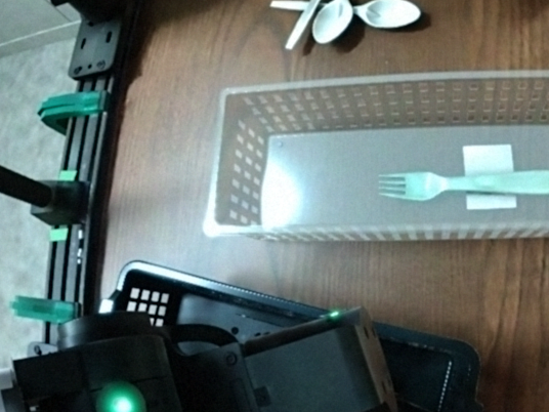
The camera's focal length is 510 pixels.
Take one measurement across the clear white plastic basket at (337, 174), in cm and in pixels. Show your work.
Real span ≈ 13.3 cm
Opposite edges: (426, 72), (430, 239)
Span in pixels = √((430 − 426)² + (239 − 72)²) = 167 px
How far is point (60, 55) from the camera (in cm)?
155.3
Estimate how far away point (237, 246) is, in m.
0.468
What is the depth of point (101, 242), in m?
0.499
